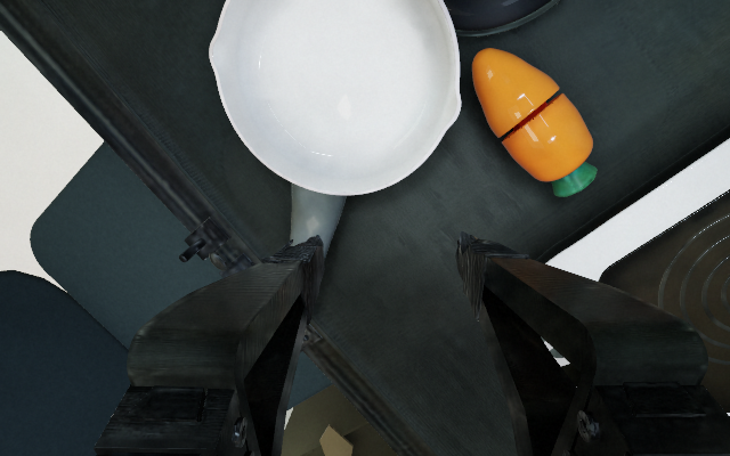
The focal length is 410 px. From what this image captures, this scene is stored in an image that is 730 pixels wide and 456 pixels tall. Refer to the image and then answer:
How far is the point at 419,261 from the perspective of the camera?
0.838 feet

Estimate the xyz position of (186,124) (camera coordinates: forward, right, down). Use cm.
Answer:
(24.7, -10.7, -6.2)

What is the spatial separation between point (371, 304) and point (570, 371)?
0.124 meters

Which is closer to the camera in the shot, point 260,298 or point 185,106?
point 260,298

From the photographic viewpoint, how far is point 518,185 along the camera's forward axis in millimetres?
229

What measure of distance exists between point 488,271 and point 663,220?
0.126m

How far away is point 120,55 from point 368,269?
0.194m

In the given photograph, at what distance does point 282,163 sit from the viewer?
22.3cm

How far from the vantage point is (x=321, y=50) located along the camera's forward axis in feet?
0.706

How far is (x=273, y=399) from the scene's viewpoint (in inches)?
4.19

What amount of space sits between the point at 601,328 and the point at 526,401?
0.131ft

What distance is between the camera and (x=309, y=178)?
0.736 ft

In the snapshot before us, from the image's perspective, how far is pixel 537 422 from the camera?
0.329 ft

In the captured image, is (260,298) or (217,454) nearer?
(217,454)

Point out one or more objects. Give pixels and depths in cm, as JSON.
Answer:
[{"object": "orange carrot", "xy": [545, 151], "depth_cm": 18.7}]

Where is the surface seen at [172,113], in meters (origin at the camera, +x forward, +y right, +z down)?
(0.245, -0.115, -0.069)

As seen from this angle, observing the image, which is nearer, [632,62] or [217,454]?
[217,454]

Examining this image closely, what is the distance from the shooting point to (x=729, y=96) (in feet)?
0.653
